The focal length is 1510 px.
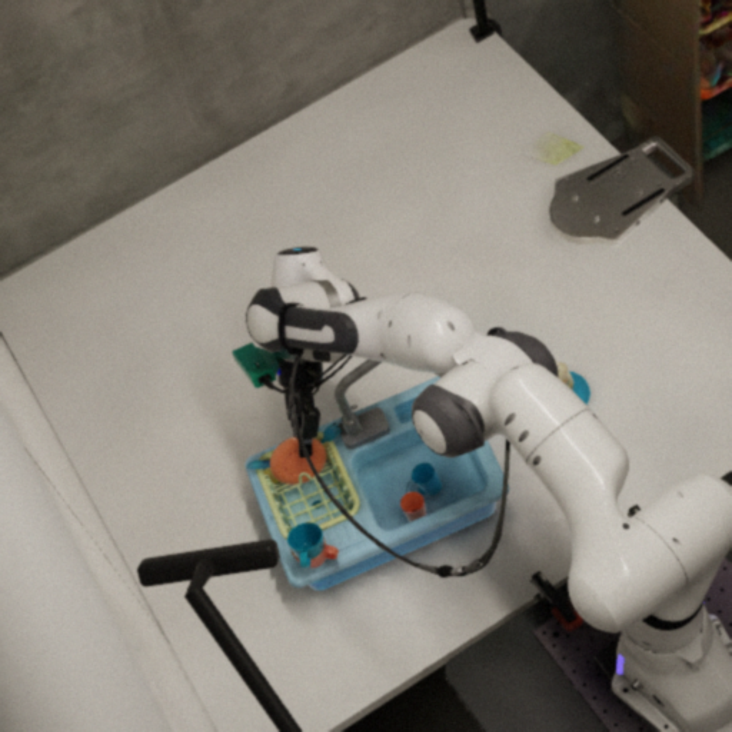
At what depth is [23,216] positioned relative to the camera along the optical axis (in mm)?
3005

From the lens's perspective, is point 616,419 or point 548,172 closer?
point 616,419

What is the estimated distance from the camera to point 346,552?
2.45 metres

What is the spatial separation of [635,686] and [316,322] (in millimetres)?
690

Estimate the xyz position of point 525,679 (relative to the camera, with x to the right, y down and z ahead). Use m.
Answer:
(0.238, 0.469, 2.255)

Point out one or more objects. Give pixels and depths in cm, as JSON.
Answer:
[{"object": "yellow dish rack", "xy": [263, 478], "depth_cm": 255.8}, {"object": "blue small cup", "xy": [433, 485], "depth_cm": 252.2}, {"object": "orange small cup", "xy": [412, 502], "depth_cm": 252.0}, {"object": "grey toy faucet", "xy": [365, 429], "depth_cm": 256.2}]

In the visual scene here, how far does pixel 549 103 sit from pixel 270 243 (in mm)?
631

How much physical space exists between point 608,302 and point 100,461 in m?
0.97

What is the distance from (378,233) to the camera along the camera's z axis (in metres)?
2.95

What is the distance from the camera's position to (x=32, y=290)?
10.024 feet

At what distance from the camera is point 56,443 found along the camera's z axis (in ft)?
8.95

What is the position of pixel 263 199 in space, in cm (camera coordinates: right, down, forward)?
(-20.7, -33.8, 306.2)

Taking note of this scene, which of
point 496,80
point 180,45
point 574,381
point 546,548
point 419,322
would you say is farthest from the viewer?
point 496,80

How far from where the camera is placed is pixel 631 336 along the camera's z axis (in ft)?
8.83

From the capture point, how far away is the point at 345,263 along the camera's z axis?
2.92m

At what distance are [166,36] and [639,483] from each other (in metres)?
1.23

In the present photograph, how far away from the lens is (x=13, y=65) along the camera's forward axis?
275.1cm

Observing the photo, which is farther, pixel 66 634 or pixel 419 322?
pixel 419 322
